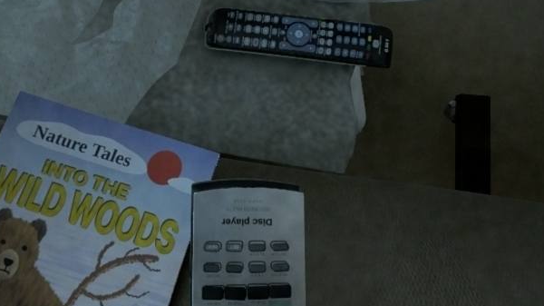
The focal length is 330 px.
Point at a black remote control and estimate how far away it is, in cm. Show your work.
Location: (255, 38)
Edge pixels: (204, 26), (392, 47)
Size in the image = √((392 − 204)² + (47 − 26)²) = 189 px
Actual size ≈ 20.7 cm
Depth = focal length × actual size ÷ size in the image = 330 × 20.7 ÷ 189 = 36.1 cm
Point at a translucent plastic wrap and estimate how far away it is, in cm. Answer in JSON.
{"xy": [125, 61], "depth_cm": 38.0}
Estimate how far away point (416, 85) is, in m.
0.961
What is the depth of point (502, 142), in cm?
94.0
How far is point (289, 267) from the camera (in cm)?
15.0
